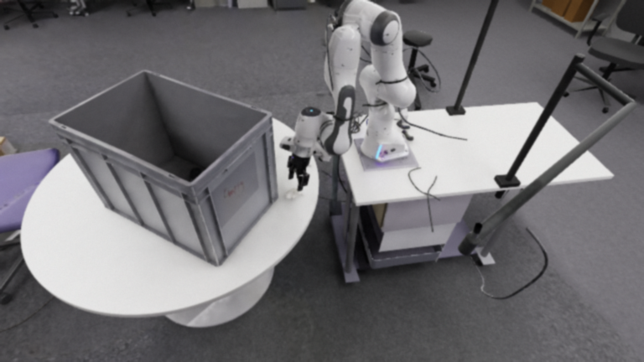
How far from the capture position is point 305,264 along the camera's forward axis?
2062mm

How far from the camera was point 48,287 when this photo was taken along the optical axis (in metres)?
1.155

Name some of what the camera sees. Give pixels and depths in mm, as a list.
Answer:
- grey plastic crate [142, 131]: 1423 mm

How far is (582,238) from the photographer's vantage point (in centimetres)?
221.7

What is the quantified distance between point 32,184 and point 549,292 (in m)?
2.815

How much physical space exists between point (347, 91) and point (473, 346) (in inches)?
56.86

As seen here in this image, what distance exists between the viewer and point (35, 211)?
1.377 meters

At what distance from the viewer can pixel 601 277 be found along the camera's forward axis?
2018 mm

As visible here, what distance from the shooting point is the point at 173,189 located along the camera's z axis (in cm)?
100.4

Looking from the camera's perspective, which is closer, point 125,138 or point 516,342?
point 125,138

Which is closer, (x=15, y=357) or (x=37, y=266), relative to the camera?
(x=37, y=266)

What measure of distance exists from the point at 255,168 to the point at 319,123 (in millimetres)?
279

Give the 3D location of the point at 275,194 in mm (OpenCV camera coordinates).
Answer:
(-194, 58, 1442)

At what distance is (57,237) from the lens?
1293 mm

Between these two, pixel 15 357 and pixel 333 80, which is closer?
pixel 333 80

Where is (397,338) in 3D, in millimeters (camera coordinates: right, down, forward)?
(381, 803, 1756)

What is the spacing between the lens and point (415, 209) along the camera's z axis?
159.8 centimetres

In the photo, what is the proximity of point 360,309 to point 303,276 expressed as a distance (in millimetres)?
373
